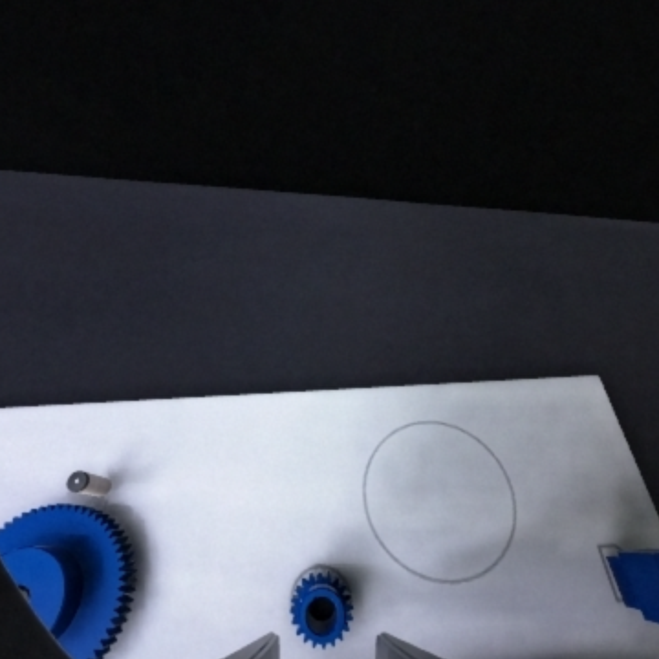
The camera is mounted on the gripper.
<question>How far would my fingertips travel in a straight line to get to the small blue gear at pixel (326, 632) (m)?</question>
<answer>0.03 m</answer>
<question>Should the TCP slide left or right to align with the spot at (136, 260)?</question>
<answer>left</answer>
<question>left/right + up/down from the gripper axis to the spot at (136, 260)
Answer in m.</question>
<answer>left by 0.11 m, then up by 0.11 m</answer>
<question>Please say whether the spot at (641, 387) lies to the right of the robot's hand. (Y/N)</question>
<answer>Y</answer>
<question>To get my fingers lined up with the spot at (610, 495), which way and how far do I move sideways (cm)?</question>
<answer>right by 12 cm</answer>
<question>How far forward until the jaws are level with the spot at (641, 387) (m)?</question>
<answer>0.10 m</answer>
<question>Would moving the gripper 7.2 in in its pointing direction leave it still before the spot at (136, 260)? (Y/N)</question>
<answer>N</answer>
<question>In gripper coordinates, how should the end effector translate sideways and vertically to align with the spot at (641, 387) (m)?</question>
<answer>right by 0.16 m, then up by 0.04 m</answer>
